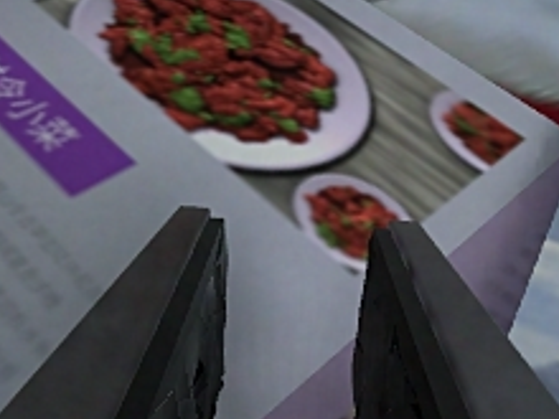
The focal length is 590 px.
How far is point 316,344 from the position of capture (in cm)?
9.7

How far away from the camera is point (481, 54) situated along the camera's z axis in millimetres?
165

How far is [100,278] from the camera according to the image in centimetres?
10.1

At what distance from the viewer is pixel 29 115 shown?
126mm

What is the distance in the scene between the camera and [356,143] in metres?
0.13

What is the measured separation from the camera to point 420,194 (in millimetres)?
124

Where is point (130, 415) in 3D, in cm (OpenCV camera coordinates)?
(-0.9, 1.3, 3.5)

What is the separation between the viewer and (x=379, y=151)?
132mm

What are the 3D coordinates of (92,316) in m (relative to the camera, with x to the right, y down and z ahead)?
(-0.015, 0.009, 0.046)

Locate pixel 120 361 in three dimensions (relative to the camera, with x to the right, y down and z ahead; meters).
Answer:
(-0.011, 0.011, 0.039)

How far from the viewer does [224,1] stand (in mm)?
163

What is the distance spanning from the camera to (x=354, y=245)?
11.3 cm

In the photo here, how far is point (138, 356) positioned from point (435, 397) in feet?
0.07
